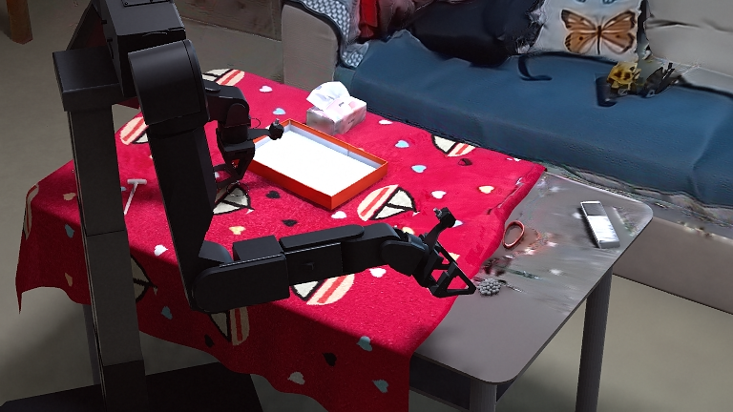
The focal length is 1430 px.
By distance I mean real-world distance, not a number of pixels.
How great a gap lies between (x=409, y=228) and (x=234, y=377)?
0.59 metres

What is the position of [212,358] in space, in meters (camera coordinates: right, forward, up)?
(-0.400, 3.720, -0.395)

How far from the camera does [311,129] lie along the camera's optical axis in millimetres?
3288

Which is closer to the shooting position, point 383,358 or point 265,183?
point 383,358

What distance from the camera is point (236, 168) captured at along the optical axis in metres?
3.10

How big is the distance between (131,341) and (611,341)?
1500 millimetres

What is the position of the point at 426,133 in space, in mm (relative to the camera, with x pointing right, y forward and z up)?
(138, 3324, 167)

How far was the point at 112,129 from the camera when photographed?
249.5 centimetres

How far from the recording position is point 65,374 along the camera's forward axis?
12.032ft

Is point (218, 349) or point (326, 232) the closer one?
point (326, 232)

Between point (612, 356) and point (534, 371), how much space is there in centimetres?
21.5

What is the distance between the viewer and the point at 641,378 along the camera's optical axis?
3.65m

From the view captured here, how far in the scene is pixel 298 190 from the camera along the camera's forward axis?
10.199 feet

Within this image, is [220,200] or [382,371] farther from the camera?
[220,200]

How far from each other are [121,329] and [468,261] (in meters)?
0.70

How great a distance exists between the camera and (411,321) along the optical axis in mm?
2732

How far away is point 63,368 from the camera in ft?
12.09
